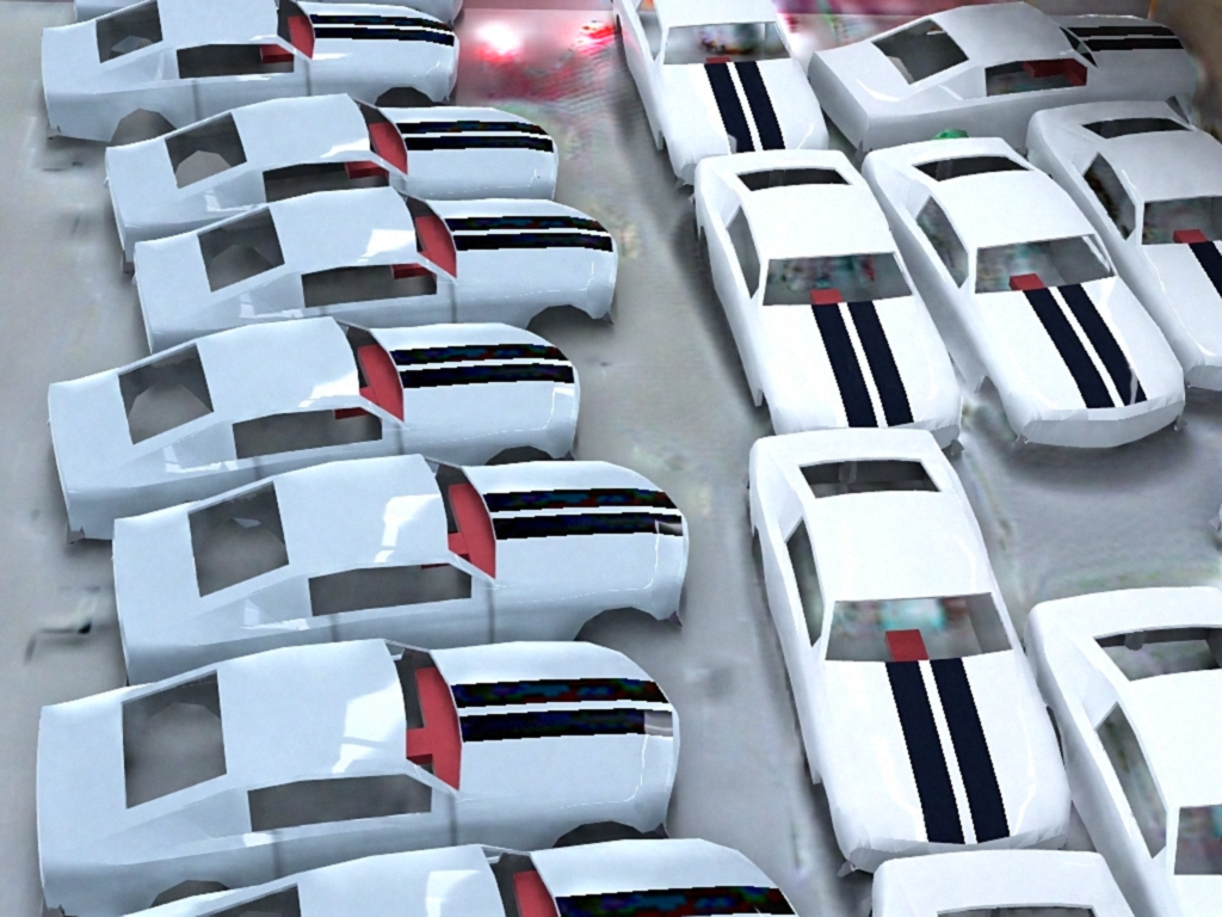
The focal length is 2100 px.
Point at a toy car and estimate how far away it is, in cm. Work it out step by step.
Location: (573, 535)
Edges: (114, 586), (687, 526)
Size in pixels = √((687 - 114)² + (586 - 526)²) = 576 px
True size ≈ 13.1 cm
Distance from the camera = focal length · true size / size in pixels = 2100 · 13.1 / 576 = 47.8 cm
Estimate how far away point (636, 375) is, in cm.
56.8
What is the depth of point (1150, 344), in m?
0.55
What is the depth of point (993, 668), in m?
0.45
